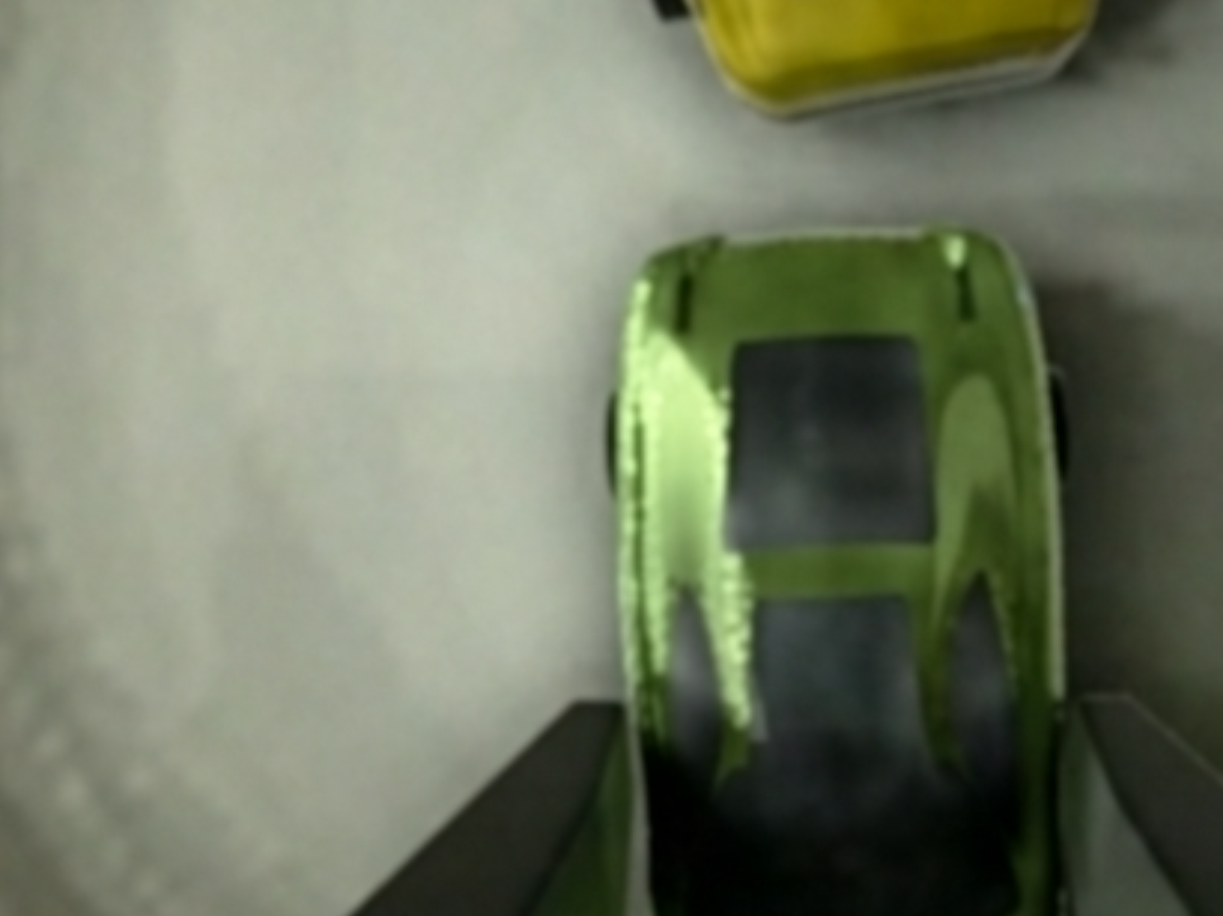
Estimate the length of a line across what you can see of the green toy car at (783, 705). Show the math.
Real span ≈ 3.1 cm
Endpoints: (632, 713), (1061, 692)
Span in the image = √((1061 − 632)² + (713 − 692)²) = 430 px
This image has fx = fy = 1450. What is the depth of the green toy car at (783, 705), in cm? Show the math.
Distance = focal length × real span / span in the image = 1450 × 3.1 / 430 = 10.5 cm
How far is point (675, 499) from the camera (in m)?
0.10
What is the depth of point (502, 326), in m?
0.12
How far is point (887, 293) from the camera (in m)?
0.10
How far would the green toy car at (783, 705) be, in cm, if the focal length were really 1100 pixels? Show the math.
Distance = focal length × real span / span in the image = 1100 × 3.1 / 430 = 7.9 cm
